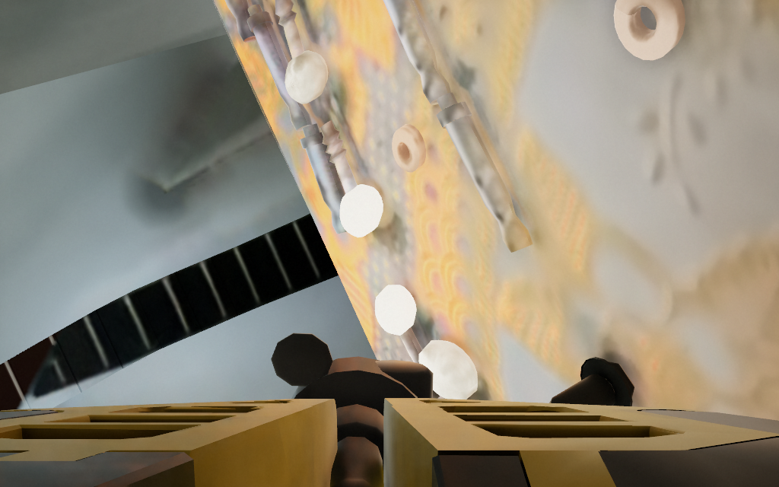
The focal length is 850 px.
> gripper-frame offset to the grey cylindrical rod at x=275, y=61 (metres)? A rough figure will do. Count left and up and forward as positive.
[0.03, 0.04, 0.17]
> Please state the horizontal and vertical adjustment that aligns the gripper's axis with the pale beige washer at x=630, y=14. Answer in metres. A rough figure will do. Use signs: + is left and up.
[-0.04, 0.05]
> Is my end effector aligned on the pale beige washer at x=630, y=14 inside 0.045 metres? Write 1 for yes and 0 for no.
0
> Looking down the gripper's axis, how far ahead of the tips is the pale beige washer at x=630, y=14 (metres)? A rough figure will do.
0.05
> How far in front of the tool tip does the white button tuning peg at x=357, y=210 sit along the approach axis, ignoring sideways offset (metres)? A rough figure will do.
0.14
